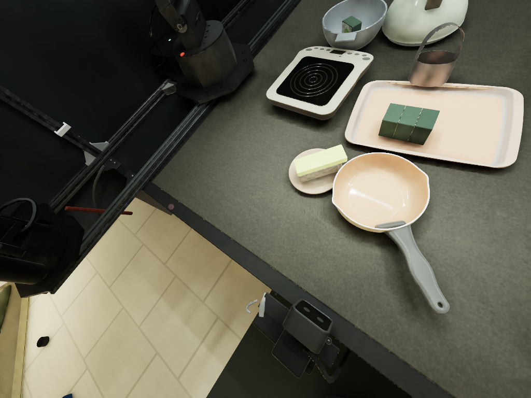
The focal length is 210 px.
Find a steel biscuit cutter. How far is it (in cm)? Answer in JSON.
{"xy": [424, 71], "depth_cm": 34.0}
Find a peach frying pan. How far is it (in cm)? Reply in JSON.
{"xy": [391, 193], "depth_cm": 31.0}
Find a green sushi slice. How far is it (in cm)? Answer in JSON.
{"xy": [405, 124], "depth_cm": 31.0}
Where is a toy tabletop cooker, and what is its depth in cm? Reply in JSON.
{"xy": [299, 93], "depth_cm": 40.3}
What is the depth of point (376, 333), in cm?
25.1
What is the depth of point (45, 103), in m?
0.43
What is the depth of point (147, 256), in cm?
130.8
